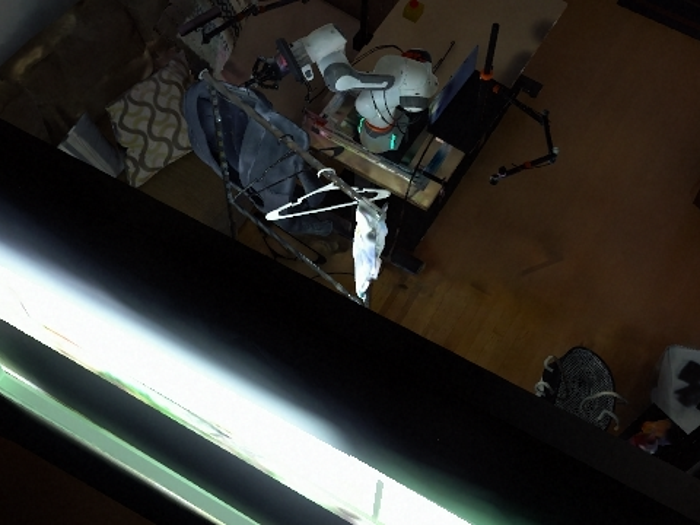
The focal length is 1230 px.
Say the depth of the patterned pillow at column 152, row 117.
A: 16.6 feet
B: 29.0 feet
A: 16.6 feet
The clothes rack at column 222, row 89 — depth?
A: 13.0 feet
B: 26.9 feet
A: 13.0 feet
Please give distance of point column 264, row 349 from the shiny cloth at column 363, row 264.
A: 3.0 feet
B: 4.6 feet
B: 4.6 feet
Measured from the camera, is point column 336, row 113 farther than the shiny cloth at column 363, row 264?
A: Yes
B: No
A: Yes
If you measured from the camera, how much farther would point column 98, row 381 be than point column 343, row 340?
A: 20.5 feet
B: 10.4 feet
C: 5.2 feet
C: 5.2 feet
Could you check which is nearer to the camera, point column 264, row 349 or point column 388, row 247?
A: point column 388, row 247
B: point column 264, row 349
B: point column 264, row 349
If you measured from the camera, would point column 110, row 490 or point column 471, row 503 be closer?
A: point column 110, row 490
B: point column 471, row 503
B: point column 471, row 503
